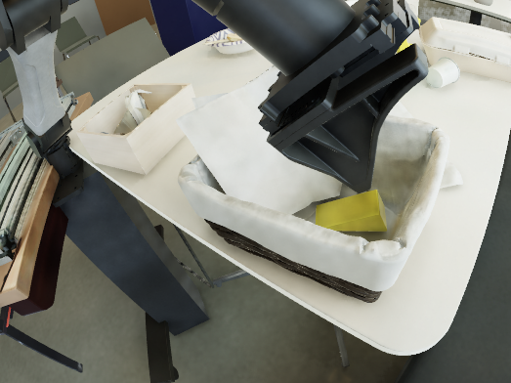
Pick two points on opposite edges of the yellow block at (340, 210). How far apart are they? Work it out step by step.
Physical size ≈ 6.3 cm
Edge pixels: (315, 210), (384, 210)
Apparent size = 384 - 315 = 69 px
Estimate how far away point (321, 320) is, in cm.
99.5
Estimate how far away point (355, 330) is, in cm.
23.5
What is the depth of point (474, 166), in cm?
33.3
